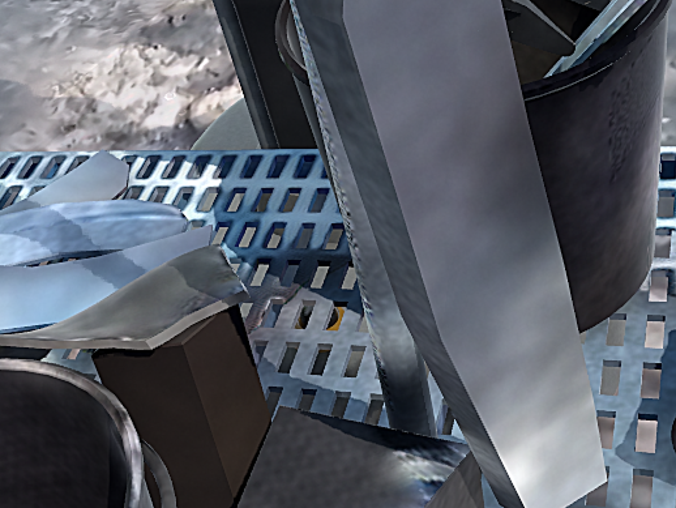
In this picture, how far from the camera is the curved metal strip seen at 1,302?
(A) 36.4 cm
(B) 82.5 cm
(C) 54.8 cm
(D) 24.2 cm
(B) 82.5 cm
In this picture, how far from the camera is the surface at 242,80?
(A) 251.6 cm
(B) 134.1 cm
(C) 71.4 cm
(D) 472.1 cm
(B) 134.1 cm
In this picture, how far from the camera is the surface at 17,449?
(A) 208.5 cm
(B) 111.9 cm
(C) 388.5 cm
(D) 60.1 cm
(D) 60.1 cm
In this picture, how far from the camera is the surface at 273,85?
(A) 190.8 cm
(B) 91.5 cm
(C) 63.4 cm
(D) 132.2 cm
(D) 132.2 cm
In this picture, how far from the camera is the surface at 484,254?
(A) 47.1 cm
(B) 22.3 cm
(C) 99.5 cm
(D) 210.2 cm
(A) 47.1 cm
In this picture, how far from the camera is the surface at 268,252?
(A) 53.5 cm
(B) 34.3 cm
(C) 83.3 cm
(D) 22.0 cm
(C) 83.3 cm
